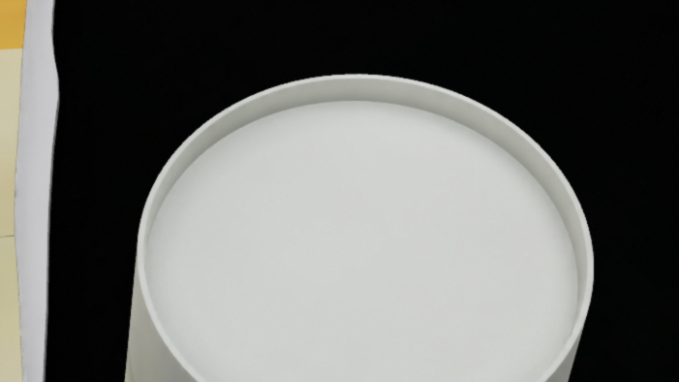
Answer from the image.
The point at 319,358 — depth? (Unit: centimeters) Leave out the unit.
11.7
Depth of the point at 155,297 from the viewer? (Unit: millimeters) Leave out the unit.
122
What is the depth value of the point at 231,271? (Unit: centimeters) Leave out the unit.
12.4
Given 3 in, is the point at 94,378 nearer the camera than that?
no
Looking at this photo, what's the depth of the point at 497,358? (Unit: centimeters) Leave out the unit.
11.8
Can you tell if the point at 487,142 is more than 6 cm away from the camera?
yes
